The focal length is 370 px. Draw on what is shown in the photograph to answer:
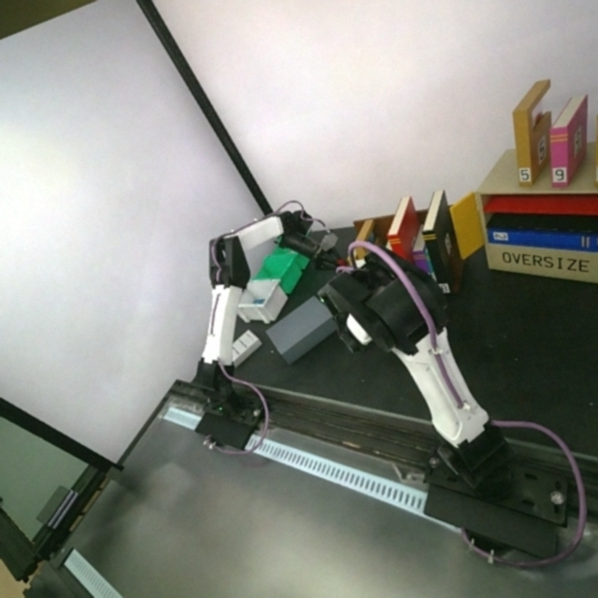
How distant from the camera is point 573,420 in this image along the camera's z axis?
62.6 centimetres

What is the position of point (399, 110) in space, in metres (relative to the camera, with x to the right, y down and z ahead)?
(0.275, -0.516, 1.009)

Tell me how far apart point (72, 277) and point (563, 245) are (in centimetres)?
115.3

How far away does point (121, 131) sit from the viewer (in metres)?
1.04

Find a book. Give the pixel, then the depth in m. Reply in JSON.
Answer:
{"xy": [570, 119], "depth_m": 0.633}

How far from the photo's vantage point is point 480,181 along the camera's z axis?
105.7cm

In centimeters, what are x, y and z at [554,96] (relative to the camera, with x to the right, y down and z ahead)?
(58.2, -46.1, 83.9)

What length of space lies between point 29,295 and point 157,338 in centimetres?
35.9

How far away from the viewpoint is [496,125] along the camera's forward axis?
3.063 ft

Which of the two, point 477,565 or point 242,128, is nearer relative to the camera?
point 477,565

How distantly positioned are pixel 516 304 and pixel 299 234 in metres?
0.60

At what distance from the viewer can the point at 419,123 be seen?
39.84 inches

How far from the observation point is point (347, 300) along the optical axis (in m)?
0.45

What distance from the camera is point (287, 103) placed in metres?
1.14

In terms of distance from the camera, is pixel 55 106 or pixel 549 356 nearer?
pixel 549 356

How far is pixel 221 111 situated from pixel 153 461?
112.0 cm

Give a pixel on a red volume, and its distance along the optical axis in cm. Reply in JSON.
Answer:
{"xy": [405, 235], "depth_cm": 88.3}

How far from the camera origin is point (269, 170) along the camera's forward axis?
136.7cm

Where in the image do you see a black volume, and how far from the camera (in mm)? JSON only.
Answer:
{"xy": [435, 222], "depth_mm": 812}

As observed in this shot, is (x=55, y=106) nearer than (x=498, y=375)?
No
